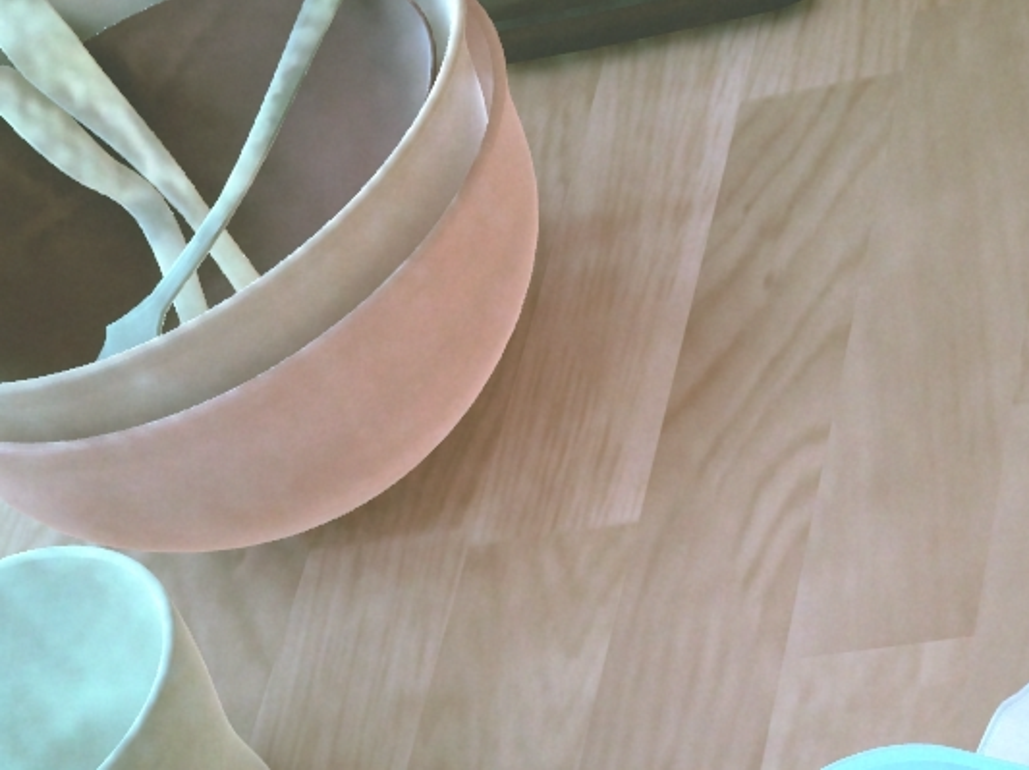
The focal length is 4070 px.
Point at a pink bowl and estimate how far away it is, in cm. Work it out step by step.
Location: (269, 437)
Edges: (112, 545), (528, 148)
Size in the image = √((528 - 112)² + (545 - 148)²) = 575 px
True size ≈ 15.1 cm
Distance from the camera = focal length × true size / size in the image = 4070 × 15.1 / 575 = 106.9 cm
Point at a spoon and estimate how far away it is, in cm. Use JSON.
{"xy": [157, 220], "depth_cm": 113.9}
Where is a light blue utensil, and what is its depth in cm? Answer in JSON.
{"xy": [153, 313], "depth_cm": 110.4}
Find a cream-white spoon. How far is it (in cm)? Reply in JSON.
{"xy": [56, 70], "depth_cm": 114.5}
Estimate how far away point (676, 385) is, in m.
1.100
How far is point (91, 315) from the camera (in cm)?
114.7
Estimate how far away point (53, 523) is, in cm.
107.7
